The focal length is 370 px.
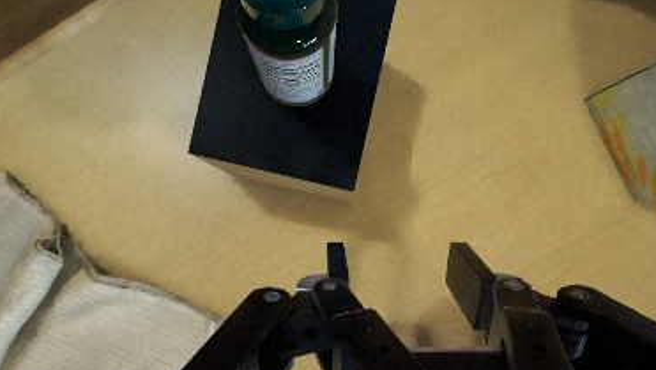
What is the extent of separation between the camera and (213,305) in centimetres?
36.0

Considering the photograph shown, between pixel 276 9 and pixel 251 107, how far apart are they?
4.39 inches

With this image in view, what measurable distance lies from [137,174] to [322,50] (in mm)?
260

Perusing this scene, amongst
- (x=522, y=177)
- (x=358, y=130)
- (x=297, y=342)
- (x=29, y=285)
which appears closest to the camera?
(x=297, y=342)

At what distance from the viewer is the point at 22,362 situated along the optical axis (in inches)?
13.37

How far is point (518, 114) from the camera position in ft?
1.26

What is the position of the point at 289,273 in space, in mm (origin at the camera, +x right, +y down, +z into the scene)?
(-38, 91, 364)

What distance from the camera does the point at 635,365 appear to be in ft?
0.31

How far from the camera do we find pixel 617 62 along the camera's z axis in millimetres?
392

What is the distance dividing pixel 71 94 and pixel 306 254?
278 millimetres

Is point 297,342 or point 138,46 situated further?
point 138,46

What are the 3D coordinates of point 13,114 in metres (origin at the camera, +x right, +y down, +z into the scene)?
(-0.306, -0.065, 0.379)

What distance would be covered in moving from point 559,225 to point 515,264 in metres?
0.06

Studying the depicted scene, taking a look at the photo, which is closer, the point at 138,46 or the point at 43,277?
the point at 43,277

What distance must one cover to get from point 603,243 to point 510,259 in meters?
0.10

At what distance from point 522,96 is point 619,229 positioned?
0.17m

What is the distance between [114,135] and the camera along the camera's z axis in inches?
14.87

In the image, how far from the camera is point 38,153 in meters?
0.38

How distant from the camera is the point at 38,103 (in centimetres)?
38.0

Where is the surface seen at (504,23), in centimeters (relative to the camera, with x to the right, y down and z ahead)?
(18.0, -15.8, 39.5)

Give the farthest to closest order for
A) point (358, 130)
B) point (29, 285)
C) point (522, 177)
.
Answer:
point (522, 177)
point (29, 285)
point (358, 130)

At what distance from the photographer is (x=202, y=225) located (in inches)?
14.52

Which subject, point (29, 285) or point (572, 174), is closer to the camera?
point (29, 285)
